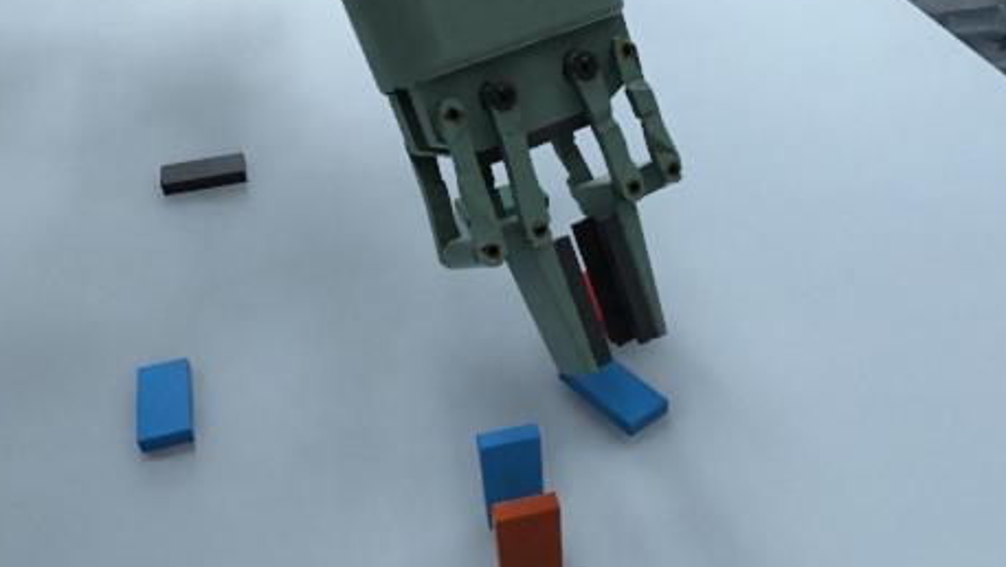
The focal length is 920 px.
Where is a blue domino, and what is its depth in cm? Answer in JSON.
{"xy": [611, 383], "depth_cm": 37.0}
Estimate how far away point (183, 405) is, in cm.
37.1
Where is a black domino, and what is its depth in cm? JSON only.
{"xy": [192, 181], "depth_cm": 49.2}
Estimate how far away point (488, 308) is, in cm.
41.7
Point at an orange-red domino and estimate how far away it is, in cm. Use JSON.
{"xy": [519, 535], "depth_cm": 28.4}
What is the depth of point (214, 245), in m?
0.461
